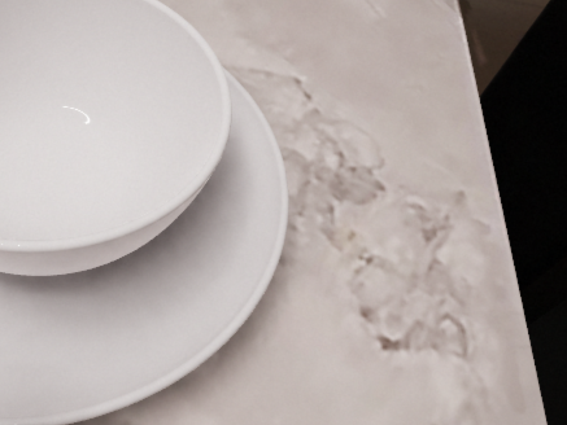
the white bowl near (68,74) distance from viewpoint:
0.227 m.
measured distance the white bowl near (68,74) to the point at (177,334):
0.111 m.
range to the point at (142,290):
0.206 m.
depth to the point at (3,334):
0.185 m.
